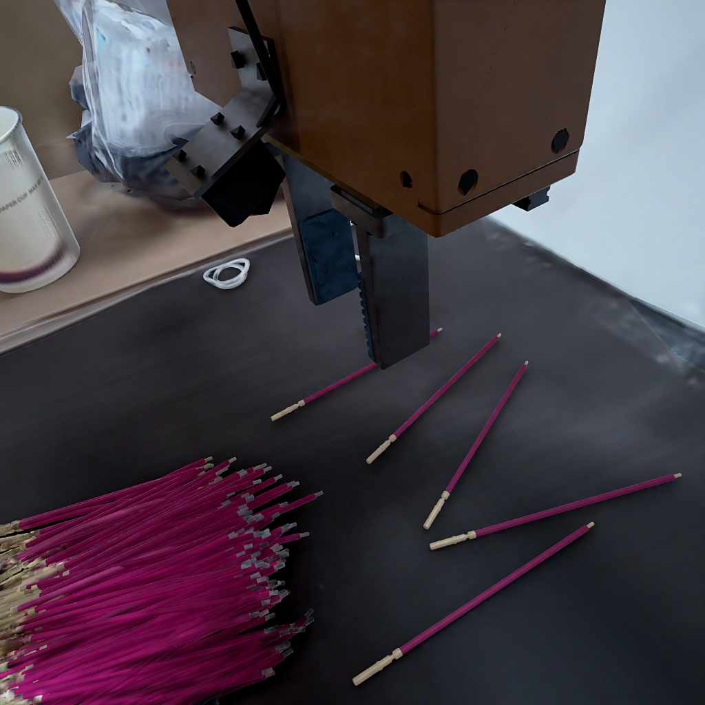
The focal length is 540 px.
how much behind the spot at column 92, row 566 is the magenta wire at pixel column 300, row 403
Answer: Seen from the camera, the magenta wire at pixel column 300, row 403 lies further off than the spot at column 92, row 566 by about 2.1in.
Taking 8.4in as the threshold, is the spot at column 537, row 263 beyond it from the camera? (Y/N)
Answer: Y
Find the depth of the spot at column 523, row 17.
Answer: The distance between the camera and the spot at column 523, row 17 comes out to 3.8in.
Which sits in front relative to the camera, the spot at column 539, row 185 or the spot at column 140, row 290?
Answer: Between the spot at column 539, row 185 and the spot at column 140, row 290, the one more in the foreground is the spot at column 539, row 185.
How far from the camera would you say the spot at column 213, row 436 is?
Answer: From the viewpoint of this photo, the spot at column 213, row 436 is 9.1in away.
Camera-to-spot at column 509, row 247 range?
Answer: From where the picture was taken, the spot at column 509, row 247 is about 12.0in away.
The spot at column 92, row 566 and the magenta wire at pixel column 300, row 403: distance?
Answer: The estimated distance from the magenta wire at pixel column 300, row 403 to the spot at column 92, row 566 is 3.8in.
